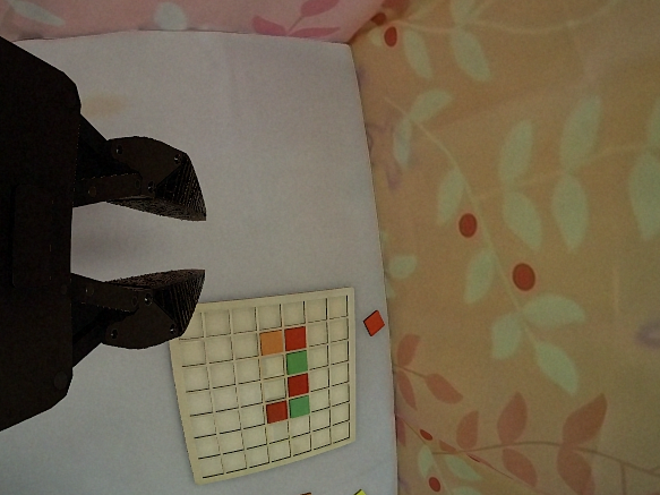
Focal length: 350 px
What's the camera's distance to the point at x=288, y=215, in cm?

38.3

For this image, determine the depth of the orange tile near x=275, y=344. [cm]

37.0

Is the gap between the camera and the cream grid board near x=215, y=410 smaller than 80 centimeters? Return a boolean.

true

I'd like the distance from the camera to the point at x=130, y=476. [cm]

28.5

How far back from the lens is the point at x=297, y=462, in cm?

39.1

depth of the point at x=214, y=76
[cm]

33.4

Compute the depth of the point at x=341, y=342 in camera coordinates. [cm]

41.5

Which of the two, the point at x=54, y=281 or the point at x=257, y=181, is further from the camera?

point at x=257, y=181

